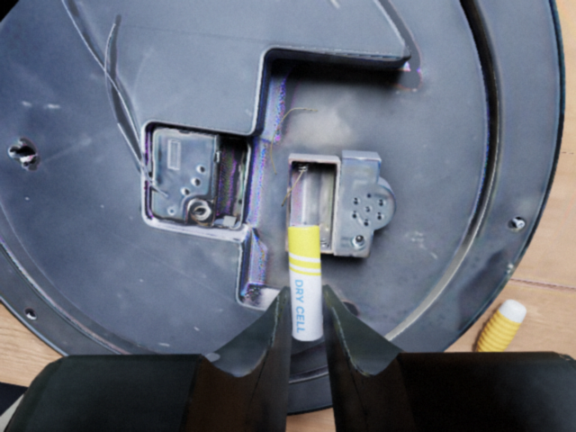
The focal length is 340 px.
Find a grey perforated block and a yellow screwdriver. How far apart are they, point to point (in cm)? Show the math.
Grey perforated block: pixel (344, 210), depth ≈ 18.8 cm
Yellow screwdriver: pixel (491, 338), depth ≈ 24.5 cm
Difference across the image ≈ 14.8 cm
Depth difference = 24.5 − 18.8 = 5.7 cm
Distance = √(difference across the image² + depth difference²) = √(14.8² + 5.7²) = 15.9 cm
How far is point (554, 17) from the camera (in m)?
0.163
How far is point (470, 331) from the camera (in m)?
0.263
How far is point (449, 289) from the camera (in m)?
0.214
